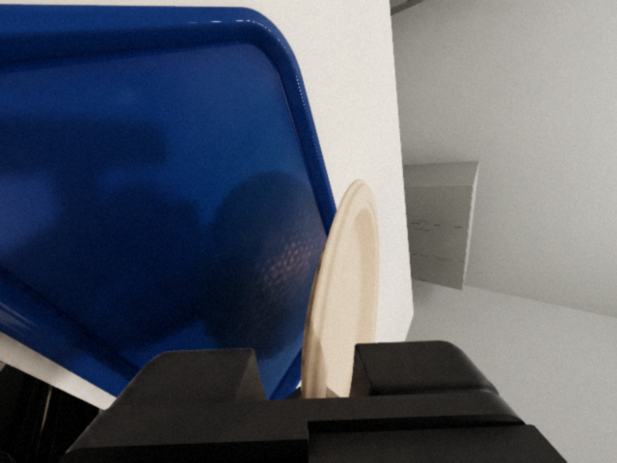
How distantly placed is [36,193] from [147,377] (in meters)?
0.16

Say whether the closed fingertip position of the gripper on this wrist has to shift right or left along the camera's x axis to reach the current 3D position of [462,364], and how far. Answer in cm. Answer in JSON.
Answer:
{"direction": "right", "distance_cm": 2.4}

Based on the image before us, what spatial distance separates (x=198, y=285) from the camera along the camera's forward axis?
208 millimetres

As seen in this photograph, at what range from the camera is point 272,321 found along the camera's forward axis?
0.29m

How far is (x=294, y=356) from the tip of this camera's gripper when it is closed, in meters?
0.23

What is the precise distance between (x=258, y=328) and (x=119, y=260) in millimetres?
167

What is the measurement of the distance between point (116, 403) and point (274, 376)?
0.32 metres

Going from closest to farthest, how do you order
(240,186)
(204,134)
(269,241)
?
1. (204,134)
2. (240,186)
3. (269,241)

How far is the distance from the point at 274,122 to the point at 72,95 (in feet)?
0.54

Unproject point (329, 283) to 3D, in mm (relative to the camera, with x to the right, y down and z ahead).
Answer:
(9, 22, 97)

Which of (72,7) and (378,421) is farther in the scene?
(72,7)

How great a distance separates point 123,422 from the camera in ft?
0.10

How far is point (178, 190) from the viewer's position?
0.608 feet

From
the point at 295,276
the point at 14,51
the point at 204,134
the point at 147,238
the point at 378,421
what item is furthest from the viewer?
the point at 295,276

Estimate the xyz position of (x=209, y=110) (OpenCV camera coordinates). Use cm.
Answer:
(-8.7, -10.6, 19.7)

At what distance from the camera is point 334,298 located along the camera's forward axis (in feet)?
0.33

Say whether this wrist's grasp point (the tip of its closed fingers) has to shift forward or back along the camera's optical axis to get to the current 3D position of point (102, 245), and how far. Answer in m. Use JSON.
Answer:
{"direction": "forward", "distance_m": 0.020}

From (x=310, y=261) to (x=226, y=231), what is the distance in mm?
153

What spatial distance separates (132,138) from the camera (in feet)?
0.52

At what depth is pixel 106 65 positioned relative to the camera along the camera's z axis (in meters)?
0.14

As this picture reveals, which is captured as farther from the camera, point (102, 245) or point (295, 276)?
point (295, 276)

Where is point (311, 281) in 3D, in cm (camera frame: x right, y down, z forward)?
(0.5, 7.7, 35.1)

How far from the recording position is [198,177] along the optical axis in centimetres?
19.6

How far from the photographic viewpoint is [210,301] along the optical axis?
0.22 metres

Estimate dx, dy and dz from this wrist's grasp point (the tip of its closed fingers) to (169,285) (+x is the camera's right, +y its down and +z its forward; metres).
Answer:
(-0.118, -0.051, 0.056)

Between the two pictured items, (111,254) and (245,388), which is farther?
(111,254)

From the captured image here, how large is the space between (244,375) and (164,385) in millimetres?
12
